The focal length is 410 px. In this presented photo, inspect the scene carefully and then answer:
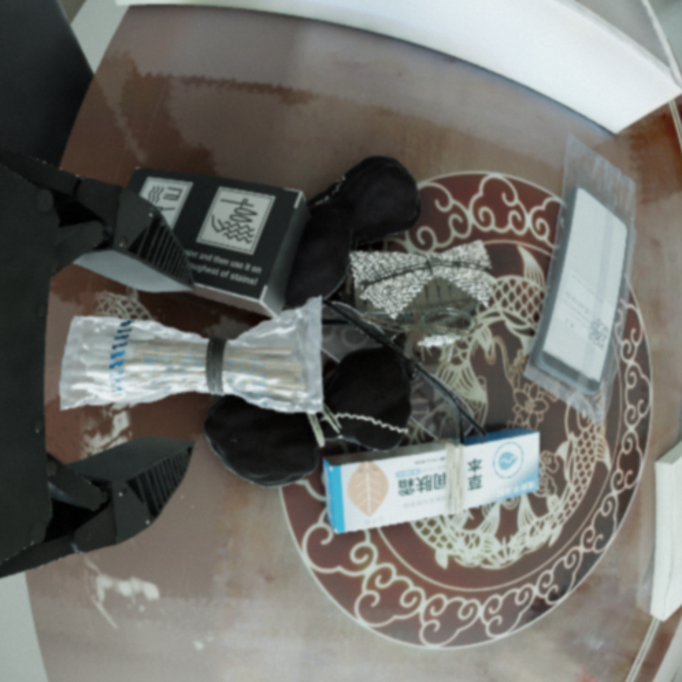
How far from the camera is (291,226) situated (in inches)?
7.42

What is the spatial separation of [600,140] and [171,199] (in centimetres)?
39.9

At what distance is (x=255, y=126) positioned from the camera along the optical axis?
0.829ft

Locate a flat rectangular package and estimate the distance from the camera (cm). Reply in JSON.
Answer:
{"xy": [575, 280], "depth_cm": 28.5}

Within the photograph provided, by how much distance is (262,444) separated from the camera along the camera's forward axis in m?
0.206

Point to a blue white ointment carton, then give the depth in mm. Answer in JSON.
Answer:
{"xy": [485, 475], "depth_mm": 242}

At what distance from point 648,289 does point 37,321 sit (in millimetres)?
448

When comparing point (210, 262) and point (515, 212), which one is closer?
point (210, 262)

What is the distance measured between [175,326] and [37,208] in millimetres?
174

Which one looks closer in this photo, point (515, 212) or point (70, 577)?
point (70, 577)

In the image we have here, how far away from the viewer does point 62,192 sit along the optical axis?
0.291 ft

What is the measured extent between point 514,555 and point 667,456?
203 millimetres

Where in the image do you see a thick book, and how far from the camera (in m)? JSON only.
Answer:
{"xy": [677, 562], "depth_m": 0.291}

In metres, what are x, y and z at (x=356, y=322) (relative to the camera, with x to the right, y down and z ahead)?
(0.009, -0.010, 0.228)

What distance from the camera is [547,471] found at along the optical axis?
0.282m

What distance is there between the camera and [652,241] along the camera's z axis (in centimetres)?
33.0

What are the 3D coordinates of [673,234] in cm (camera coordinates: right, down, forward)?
(37.1, -12.3, 34.1)

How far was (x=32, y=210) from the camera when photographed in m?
0.064

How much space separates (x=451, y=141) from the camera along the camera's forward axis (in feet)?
0.929

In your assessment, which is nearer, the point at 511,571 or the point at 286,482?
the point at 286,482
